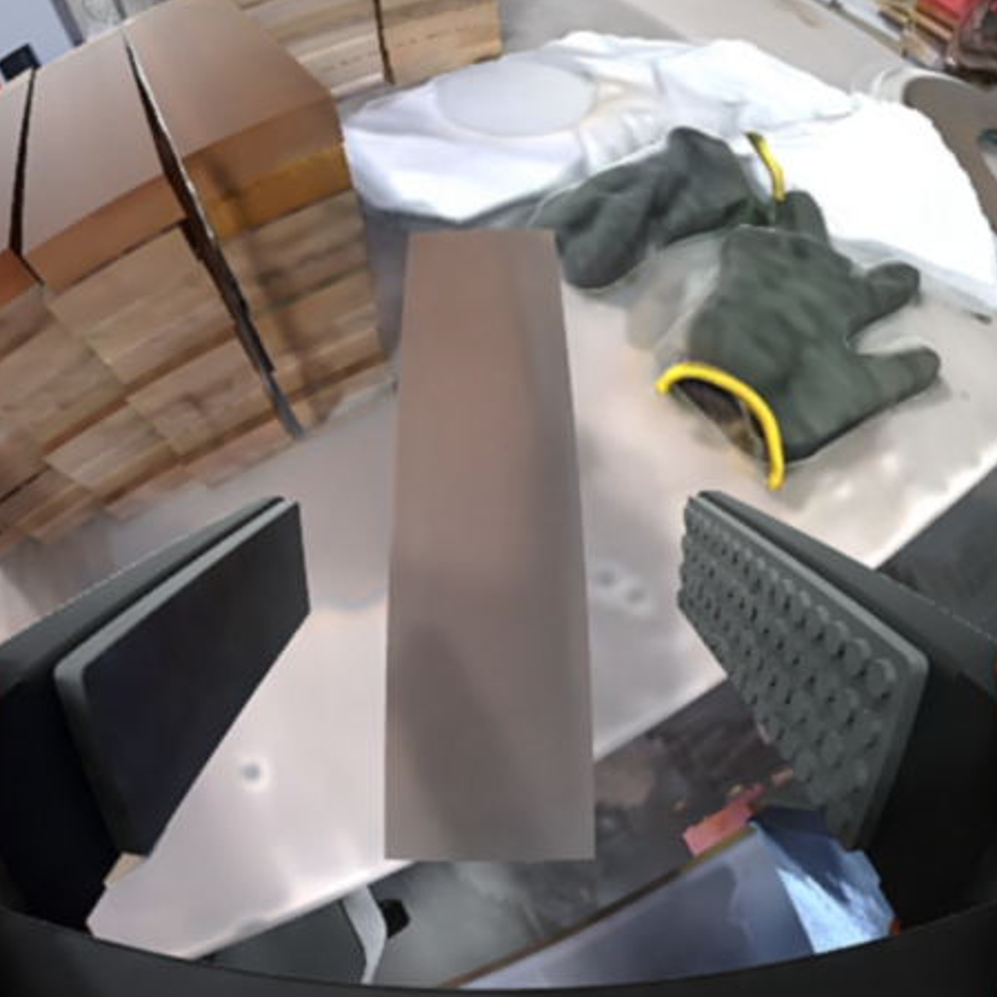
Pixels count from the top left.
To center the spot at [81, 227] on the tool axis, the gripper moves 11 cm left and 8 cm up.
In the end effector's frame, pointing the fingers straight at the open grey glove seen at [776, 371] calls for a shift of 13 cm right and 4 cm up.
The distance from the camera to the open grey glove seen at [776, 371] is 26 cm.
